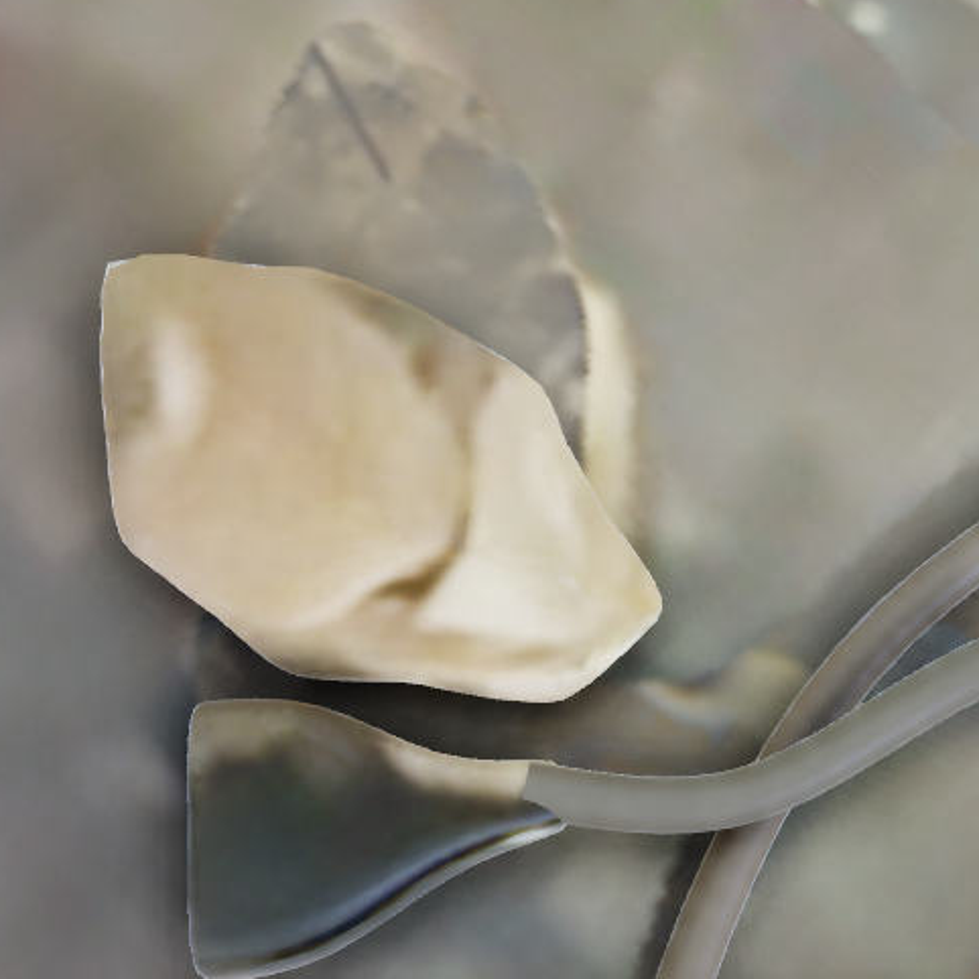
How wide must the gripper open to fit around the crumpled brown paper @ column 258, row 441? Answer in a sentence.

Measured across, the crumpled brown paper @ column 258, row 441 comes to 61 mm.

